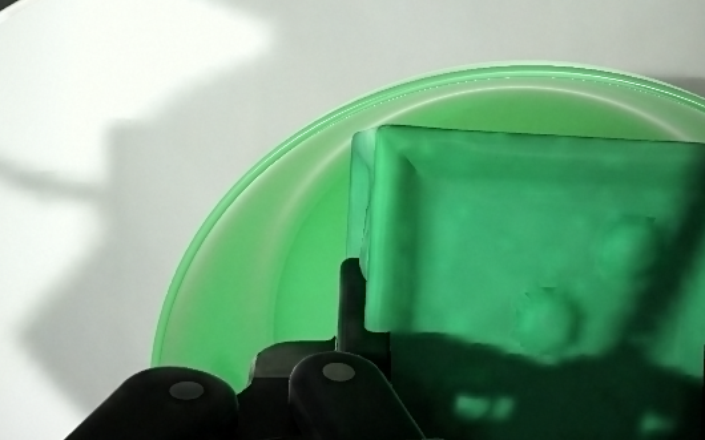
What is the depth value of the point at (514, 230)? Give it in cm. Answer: Around 14.0 cm.
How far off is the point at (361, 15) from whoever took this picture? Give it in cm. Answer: Around 25.3 cm.
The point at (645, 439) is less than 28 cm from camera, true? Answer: Yes.
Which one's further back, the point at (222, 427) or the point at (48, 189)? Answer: The point at (48, 189).
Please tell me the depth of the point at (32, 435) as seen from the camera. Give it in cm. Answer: Around 31.2 cm.
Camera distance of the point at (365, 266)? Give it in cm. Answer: Around 15.4 cm.
